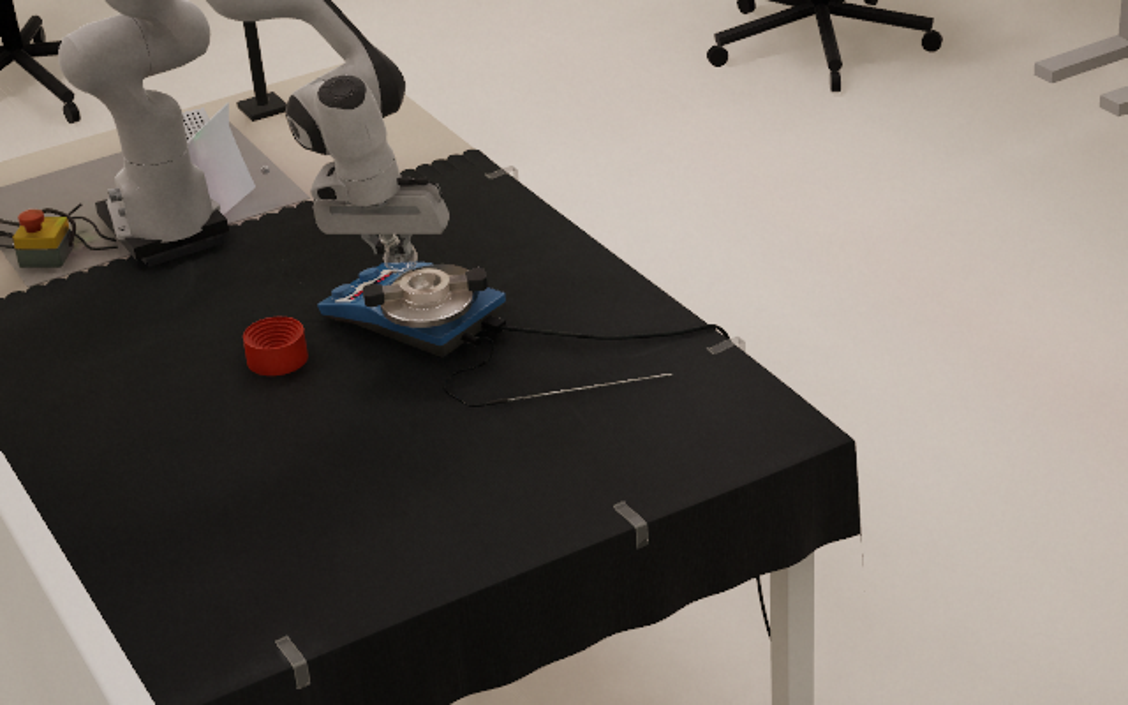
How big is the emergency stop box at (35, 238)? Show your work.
Real span ~ 9.4 cm
Opposite edges: (12, 238), (68, 238)
Apparent span = 68 - 12 = 56 px
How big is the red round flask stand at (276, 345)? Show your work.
Real span ~ 9.3 cm
Opposite edges: (245, 351), (304, 341)
Apparent span = sqrt((304 - 245)**2 + (351 - 341)**2) = 60 px
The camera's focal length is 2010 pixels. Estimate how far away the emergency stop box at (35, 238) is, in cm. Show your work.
Distance = focal length * real span / apparent span = 2010 * 9.4 / 56 = 337.4 cm
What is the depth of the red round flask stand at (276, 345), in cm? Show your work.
Distance = focal length * real span / apparent span = 2010 * 9.3 / 60 = 311.6 cm
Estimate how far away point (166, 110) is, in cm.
332.9
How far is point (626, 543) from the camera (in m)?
2.726
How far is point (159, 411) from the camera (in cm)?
304.4
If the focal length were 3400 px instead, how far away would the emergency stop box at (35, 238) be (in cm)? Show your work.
Distance = focal length * real span / apparent span = 3400 * 9.4 / 56 = 570.7 cm
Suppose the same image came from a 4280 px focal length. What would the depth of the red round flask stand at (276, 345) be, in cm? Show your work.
Distance = focal length * real span / apparent span = 4280 * 9.3 / 60 = 663.4 cm
